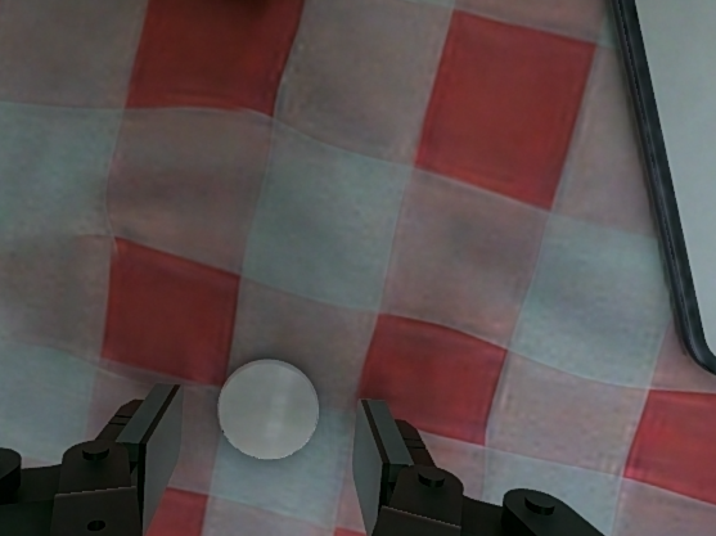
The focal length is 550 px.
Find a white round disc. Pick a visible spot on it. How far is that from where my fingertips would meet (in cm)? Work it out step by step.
Where the fingertips would meet: pixel (267, 432), depth ≈ 14.8 cm
White round disc: pixel (261, 428), depth ≈ 16.0 cm
Forward = object depth - fingertip depth = 16.0 - 14.8 = 1.2 cm
Right of the fingertips ≈ -0.2 cm
Down from the fingertips ≈ 0.3 cm
Straight-line distance = sqrt(forward^2 + right^2 + down^2) = sqrt(1.2^2 + (-0.2)^2 + 0.3^2) = 1.3 cm
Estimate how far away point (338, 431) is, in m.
0.17
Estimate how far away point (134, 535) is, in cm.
7.6
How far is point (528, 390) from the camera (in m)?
0.17
